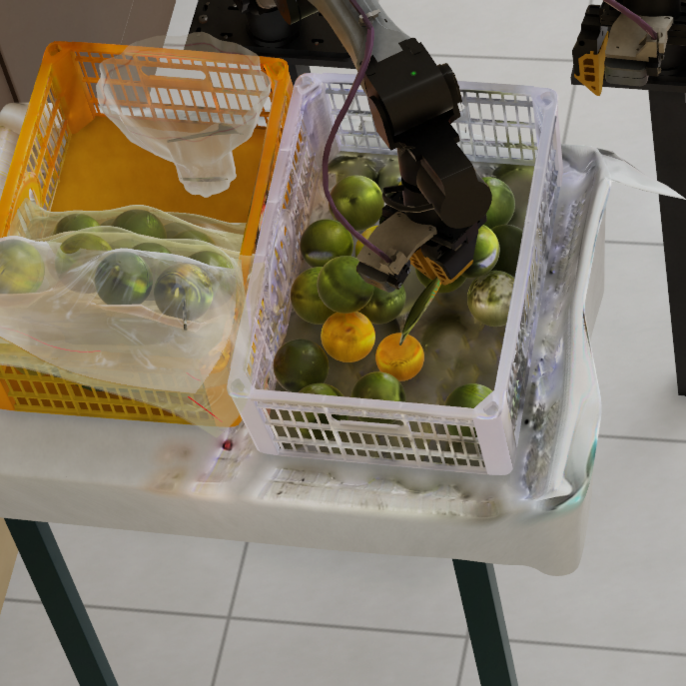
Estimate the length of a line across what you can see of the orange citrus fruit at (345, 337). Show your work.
True size ≈ 5.8 cm
Edge pixels: (321, 338), (375, 336)
Size in pixels = √((375 − 321)² + (338 − 336)²) = 54 px
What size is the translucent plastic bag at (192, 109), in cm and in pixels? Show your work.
True size ≈ 18.7 cm
Edge pixels: (100, 72), (251, 133)
Size in pixels = √((251 − 100)² + (133 − 72)²) = 163 px
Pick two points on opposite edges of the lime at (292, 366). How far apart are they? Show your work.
True size ≈ 6.0 cm
Edge pixels: (273, 373), (326, 355)
Size in pixels = √((326 − 273)² + (373 − 355)²) = 56 px
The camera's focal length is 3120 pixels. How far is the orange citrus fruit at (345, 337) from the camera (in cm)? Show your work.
Depth = focal length × true size ÷ size in pixels = 3120 × 5.8 ÷ 54 = 335.1 cm
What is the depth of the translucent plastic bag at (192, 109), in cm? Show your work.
Depth = focal length × true size ÷ size in pixels = 3120 × 18.7 ÷ 163 = 357.9 cm
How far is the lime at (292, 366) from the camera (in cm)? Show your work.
Depth = focal length × true size ÷ size in pixels = 3120 × 6.0 ÷ 56 = 334.3 cm
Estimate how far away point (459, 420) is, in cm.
318.5
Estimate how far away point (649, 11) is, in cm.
307.7
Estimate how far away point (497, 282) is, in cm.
332.7
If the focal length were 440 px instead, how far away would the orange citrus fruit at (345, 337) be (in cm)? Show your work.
Depth = focal length × true size ÷ size in pixels = 440 × 5.8 ÷ 54 = 47.3 cm
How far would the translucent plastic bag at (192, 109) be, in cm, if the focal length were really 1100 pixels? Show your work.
Depth = focal length × true size ÷ size in pixels = 1100 × 18.7 ÷ 163 = 126.2 cm
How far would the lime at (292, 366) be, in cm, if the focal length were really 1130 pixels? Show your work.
Depth = focal length × true size ÷ size in pixels = 1130 × 6.0 ÷ 56 = 121.1 cm
